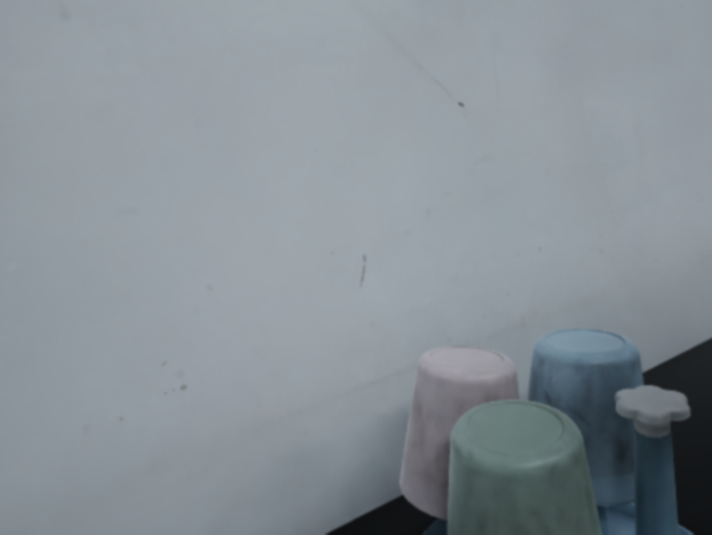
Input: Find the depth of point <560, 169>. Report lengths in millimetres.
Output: ~518 mm.
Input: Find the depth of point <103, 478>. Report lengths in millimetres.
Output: ~340 mm.
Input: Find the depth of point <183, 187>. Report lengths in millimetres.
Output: ~349 mm.
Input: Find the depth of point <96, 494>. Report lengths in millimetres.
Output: ~339 mm.
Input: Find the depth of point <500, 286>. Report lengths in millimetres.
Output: ~494 mm.
